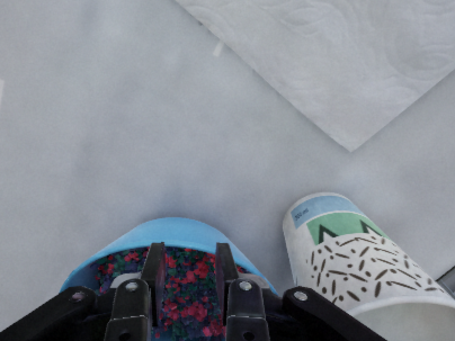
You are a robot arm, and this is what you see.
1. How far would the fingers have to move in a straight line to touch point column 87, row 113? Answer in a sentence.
The distance separating point column 87, row 113 from the fingertips is 0.132 m.
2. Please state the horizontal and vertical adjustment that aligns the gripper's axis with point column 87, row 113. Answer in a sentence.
The sideways and vertical offset from the gripper's axis to point column 87, row 113 is 0.076 m left and 0.075 m up.
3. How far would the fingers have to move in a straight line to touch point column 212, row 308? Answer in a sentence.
The distance separating point column 212, row 308 from the fingertips is 0.141 m.
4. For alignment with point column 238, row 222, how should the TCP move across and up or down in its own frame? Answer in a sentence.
To center point column 238, row 222 on the tool axis, the gripper moves 0.042 m right and 0.019 m down.
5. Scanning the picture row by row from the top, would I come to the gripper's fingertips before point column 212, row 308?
Yes.
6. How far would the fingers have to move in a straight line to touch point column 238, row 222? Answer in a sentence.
The distance separating point column 238, row 222 from the fingertips is 0.110 m.
